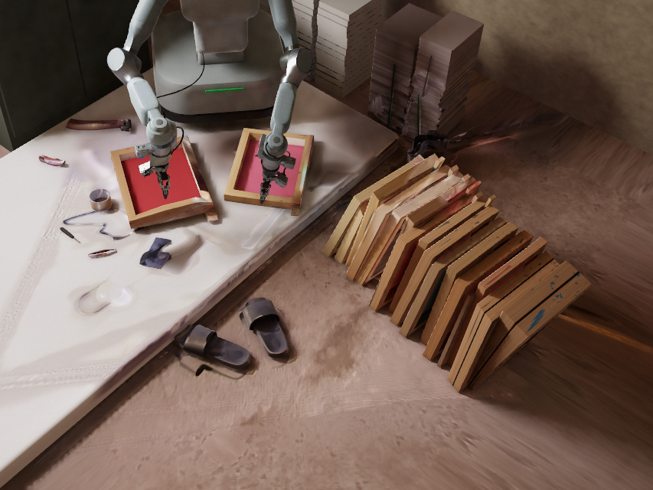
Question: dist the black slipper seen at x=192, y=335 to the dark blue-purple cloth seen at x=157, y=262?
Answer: about 37 centimetres

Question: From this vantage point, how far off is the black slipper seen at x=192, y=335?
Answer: about 297 centimetres

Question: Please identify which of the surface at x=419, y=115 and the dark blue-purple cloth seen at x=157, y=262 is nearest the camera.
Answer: the dark blue-purple cloth seen at x=157, y=262

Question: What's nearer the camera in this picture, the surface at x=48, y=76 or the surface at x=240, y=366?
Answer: the surface at x=240, y=366

